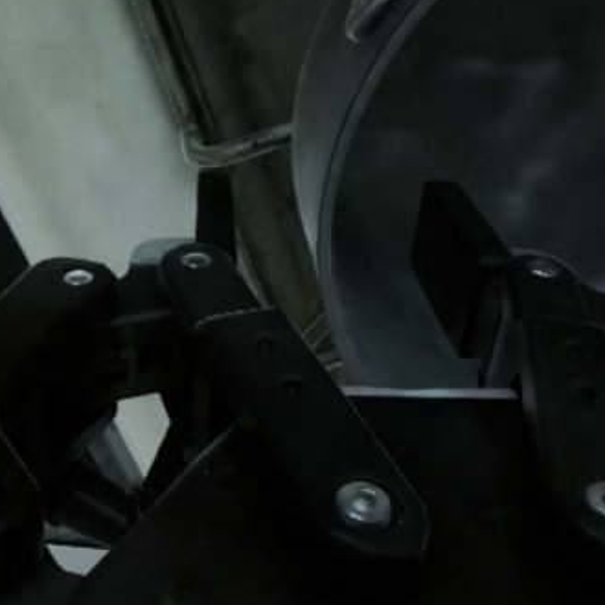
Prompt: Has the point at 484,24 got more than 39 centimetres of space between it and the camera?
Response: Nope

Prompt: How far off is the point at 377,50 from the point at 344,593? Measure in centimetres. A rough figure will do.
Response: 11 centimetres

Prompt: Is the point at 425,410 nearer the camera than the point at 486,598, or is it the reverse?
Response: The point at 486,598

